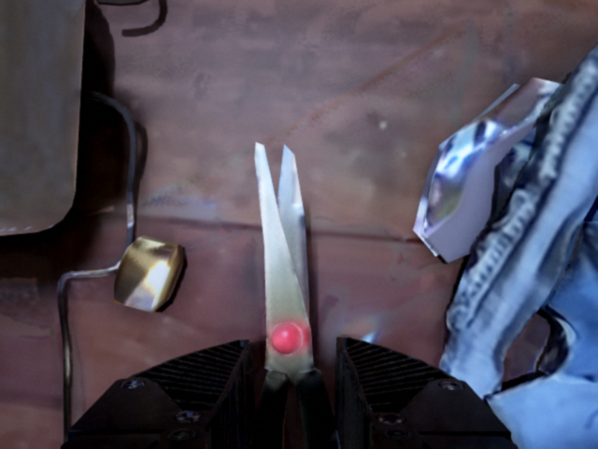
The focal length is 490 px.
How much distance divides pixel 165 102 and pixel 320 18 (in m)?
0.08

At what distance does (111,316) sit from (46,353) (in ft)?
0.11

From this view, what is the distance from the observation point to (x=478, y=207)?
0.22 meters

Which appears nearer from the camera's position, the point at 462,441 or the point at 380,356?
the point at 462,441

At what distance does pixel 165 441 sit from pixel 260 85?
0.582 feet

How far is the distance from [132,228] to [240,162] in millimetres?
58

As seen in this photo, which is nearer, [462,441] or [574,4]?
[462,441]

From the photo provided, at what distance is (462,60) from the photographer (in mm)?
227

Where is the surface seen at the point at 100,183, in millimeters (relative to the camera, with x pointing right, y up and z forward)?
(-92, 19, 227)

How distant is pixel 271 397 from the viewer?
148 millimetres

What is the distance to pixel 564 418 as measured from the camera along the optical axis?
213 millimetres

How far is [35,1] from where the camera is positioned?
0.534ft

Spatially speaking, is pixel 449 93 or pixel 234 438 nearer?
pixel 234 438

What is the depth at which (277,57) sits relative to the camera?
22.7cm

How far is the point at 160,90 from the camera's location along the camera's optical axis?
0.23 meters

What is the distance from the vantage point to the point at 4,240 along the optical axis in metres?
0.23

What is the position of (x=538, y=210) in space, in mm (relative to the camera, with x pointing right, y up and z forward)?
(94, 6, 191)
